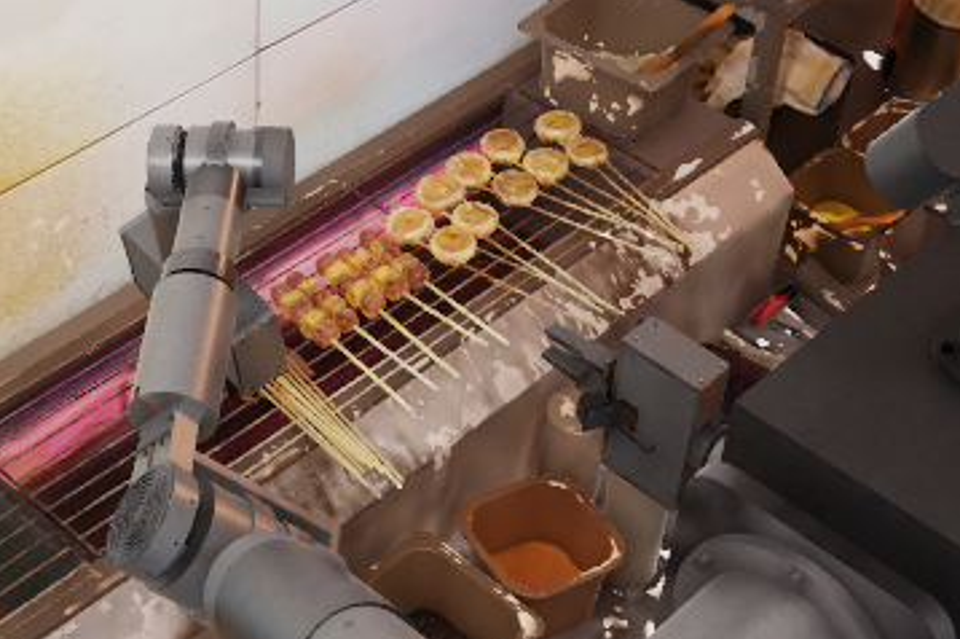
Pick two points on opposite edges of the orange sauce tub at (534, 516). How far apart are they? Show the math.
Real span ≈ 13.7 cm
Edges: (498, 488), (592, 607)
Span in pixels = √((592 − 498)² + (607 − 488)²) = 152 px
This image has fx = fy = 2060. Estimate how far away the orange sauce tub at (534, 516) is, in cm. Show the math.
Depth = focal length × real span / span in pixels = 2060 × 13.7 / 152 = 185.7 cm
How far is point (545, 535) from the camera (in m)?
1.957
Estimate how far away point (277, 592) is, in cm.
116.4
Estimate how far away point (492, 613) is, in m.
1.831
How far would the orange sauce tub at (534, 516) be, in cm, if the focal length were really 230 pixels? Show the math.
Depth = focal length × real span / span in pixels = 230 × 13.7 / 152 = 20.7 cm
